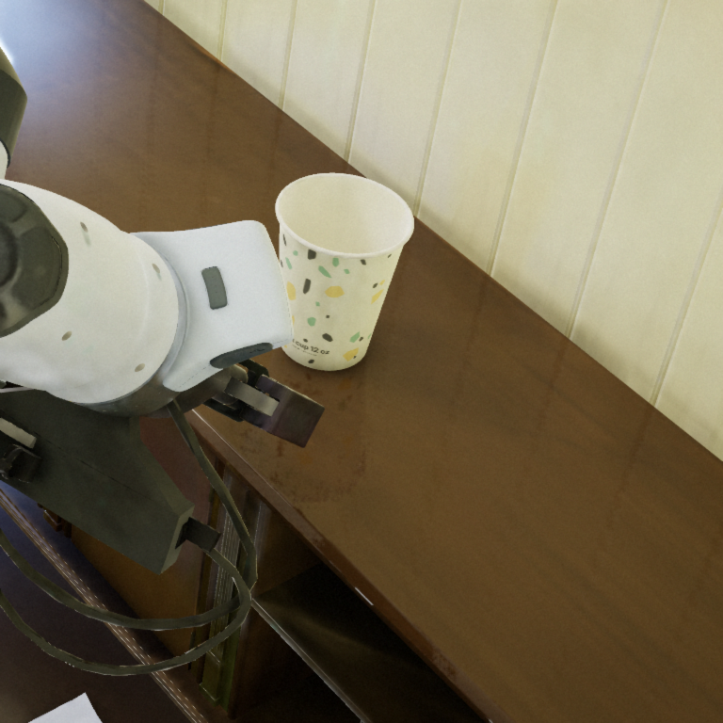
pixel (534, 120) distance from viewpoint	4.0 feet
less depth (pixel (163, 0) vs the patterned paper cup at pixel (346, 280))	The patterned paper cup at pixel (346, 280)
sensor-to-pixel (251, 490) distance	3.6 feet
camera range to pixel (442, 87)	4.2 feet
pixel (156, 8) camera depth	5.0 feet
further back: pixel (457, 283) or pixel (139, 27)	Pixel (139, 27)
